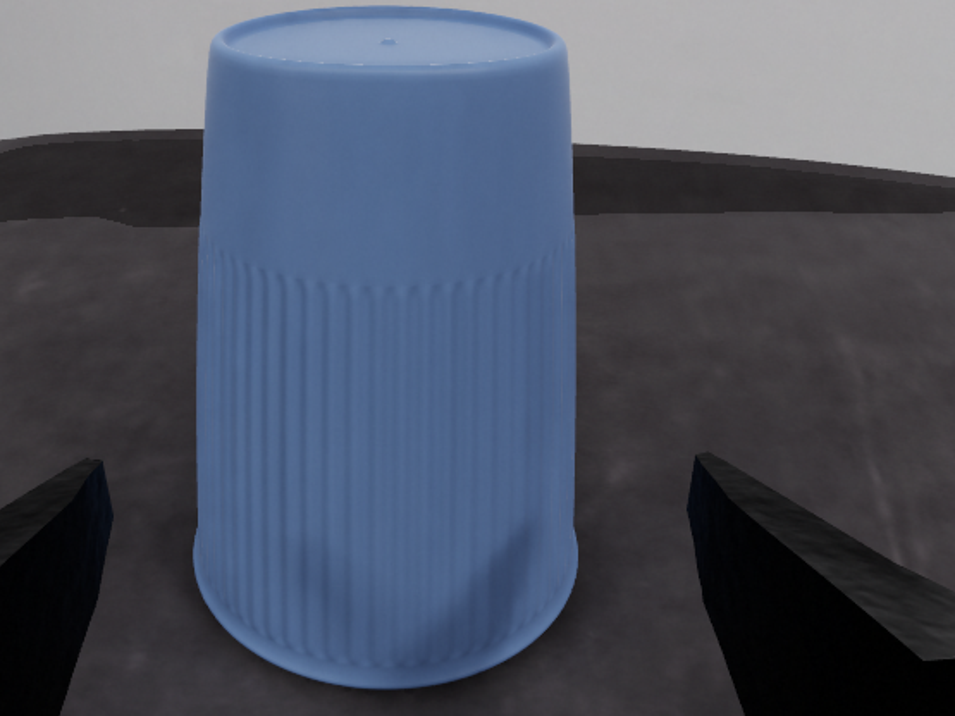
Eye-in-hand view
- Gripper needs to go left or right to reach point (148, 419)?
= left
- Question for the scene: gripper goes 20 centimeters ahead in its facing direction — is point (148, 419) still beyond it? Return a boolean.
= false
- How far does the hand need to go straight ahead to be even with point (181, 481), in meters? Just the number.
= 0.08
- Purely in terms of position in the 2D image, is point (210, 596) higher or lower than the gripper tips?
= lower
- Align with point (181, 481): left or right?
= left
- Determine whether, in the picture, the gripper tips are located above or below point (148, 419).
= below
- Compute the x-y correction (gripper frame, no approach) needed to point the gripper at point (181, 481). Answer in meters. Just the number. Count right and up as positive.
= [-0.05, -0.05]
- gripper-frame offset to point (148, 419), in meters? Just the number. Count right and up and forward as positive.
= [-0.07, -0.05, 0.10]
